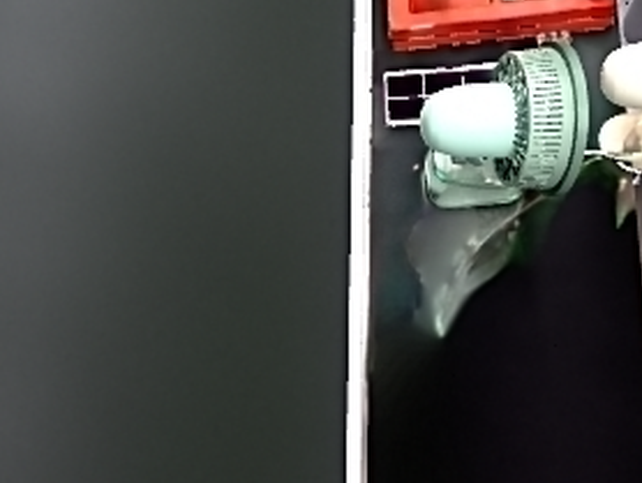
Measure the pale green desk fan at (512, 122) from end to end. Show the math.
Actual size ≈ 19.2 cm
Edge pixels: (423, 134), (588, 113)
Size in the image = √((588 − 423)² + (134 − 113)²) = 166 px
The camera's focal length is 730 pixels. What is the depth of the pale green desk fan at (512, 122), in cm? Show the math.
Depth = focal length × actual size ÷ size in the image = 730 × 19.2 ÷ 166 = 84.4 cm
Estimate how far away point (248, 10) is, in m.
0.749
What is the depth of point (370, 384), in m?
1.077
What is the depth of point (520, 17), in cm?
113.3
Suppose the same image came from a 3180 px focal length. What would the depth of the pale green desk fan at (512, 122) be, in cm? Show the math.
Depth = focal length × actual size ÷ size in the image = 3180 × 19.2 ÷ 166 = 367.8 cm
